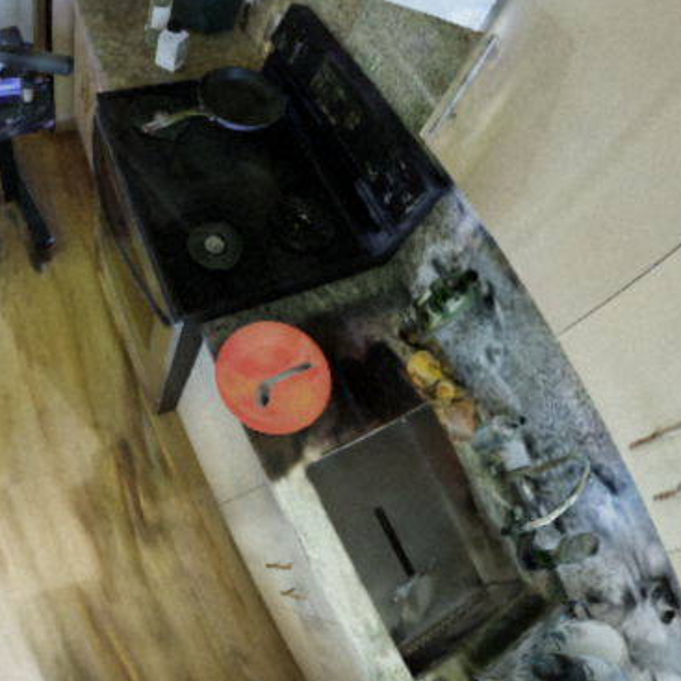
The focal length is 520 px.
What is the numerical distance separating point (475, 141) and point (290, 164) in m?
0.79

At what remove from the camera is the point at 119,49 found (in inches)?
56.68

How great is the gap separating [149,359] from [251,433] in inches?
23.75

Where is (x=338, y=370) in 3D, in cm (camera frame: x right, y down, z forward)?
(-0.4, 7.3, 129.0)

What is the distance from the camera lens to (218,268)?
1.19 metres

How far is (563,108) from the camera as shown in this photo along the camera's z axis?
61.7 cm

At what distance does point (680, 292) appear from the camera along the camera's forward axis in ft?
1.90

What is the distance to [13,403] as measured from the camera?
1.74 metres

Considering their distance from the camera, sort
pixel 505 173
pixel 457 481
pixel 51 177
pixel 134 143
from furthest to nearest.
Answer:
pixel 51 177, pixel 457 481, pixel 134 143, pixel 505 173

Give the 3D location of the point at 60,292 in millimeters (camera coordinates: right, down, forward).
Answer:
(-1177, -169, 1973)

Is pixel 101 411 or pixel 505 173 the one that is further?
pixel 101 411

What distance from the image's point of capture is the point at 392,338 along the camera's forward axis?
4.554 feet

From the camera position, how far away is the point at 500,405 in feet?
4.33

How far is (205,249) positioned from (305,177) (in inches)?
15.28

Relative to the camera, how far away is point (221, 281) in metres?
1.21

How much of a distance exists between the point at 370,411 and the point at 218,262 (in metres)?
0.52

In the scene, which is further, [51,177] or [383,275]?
[51,177]
